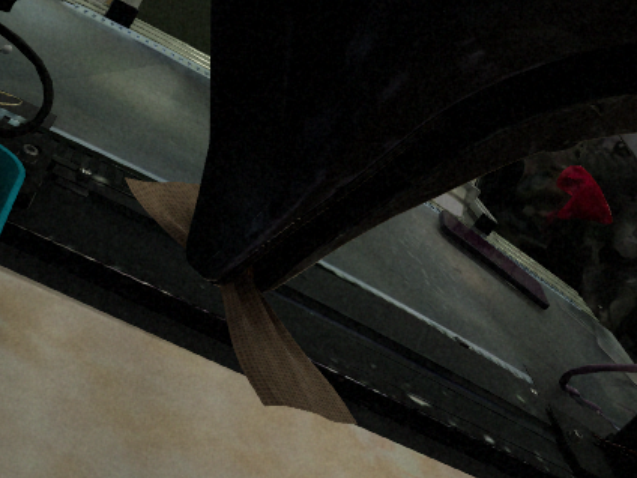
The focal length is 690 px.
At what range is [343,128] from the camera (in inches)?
4.53

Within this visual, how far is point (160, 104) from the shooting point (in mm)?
575

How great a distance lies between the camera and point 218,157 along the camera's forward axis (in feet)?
0.490

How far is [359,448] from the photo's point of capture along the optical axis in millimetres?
329

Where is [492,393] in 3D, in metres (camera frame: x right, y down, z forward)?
(0.128, 0.109, 0.483)

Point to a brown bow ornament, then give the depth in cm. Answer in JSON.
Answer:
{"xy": [247, 325], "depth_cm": 13.8}

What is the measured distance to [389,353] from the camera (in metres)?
0.437

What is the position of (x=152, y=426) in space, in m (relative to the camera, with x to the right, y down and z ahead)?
(-0.064, 0.072, 0.252)

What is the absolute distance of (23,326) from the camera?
0.829ft

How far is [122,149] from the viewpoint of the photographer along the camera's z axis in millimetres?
446

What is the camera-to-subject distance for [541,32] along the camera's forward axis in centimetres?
9.3
